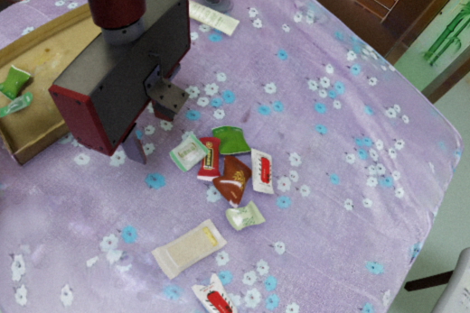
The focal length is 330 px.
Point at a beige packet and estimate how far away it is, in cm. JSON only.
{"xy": [189, 249], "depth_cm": 41.1}
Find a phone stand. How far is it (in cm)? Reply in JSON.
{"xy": [211, 2], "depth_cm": 64.1}
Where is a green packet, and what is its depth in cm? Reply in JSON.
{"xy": [231, 146], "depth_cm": 49.2}
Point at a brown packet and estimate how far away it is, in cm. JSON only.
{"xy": [233, 170], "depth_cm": 47.7}
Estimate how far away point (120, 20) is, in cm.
21.5
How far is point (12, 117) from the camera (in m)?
0.399
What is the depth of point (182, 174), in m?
0.470
